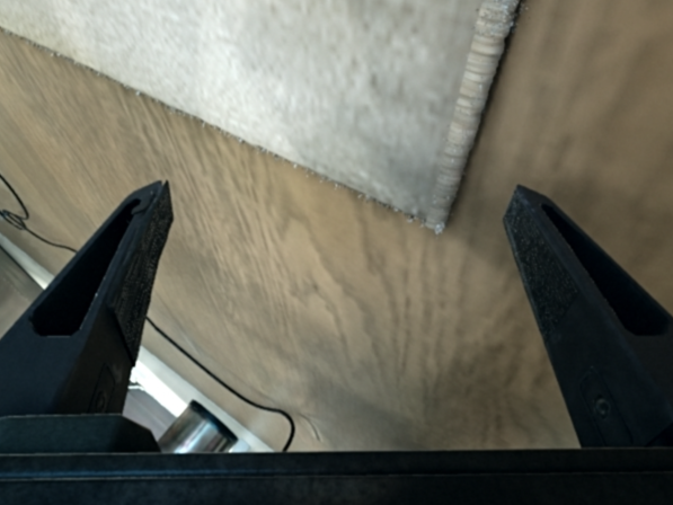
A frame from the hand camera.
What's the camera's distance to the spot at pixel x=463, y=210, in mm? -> Approx. 184 mm
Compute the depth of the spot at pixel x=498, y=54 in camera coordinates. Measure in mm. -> Approx. 127 mm
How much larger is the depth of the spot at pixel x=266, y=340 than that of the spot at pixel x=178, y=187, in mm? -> Approx. 152 mm
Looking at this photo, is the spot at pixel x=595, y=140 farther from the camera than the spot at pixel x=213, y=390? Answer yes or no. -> No
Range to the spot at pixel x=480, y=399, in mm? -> Approx. 292 mm
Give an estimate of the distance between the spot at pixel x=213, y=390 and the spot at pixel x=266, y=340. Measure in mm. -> Approx. 623 mm
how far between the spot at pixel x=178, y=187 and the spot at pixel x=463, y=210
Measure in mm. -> Approx. 229 mm
